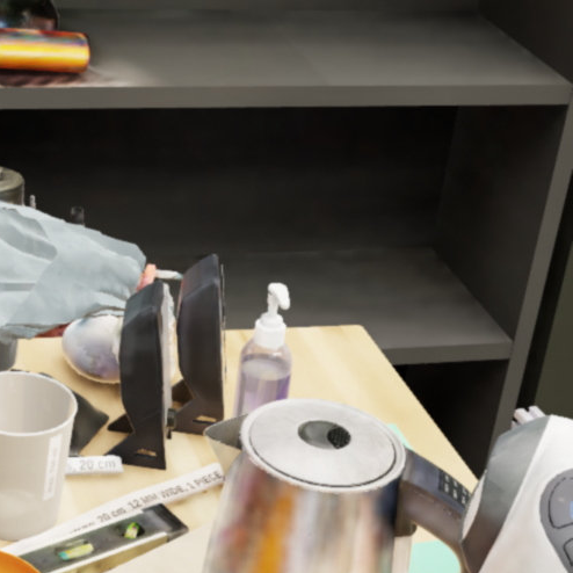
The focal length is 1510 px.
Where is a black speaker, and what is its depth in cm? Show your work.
Location: (152, 430)
Edge pixels: (135, 466), (162, 283)
Size in pixels = √((162 - 135)² + (466 - 283)²) = 185 px
Real size ≈ 17.4 cm
Depth = focal length · real size / size in pixels = 1510 · 17.4 / 185 = 142.0 cm
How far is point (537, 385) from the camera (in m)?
2.43
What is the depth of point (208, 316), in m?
1.40
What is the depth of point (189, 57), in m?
2.15
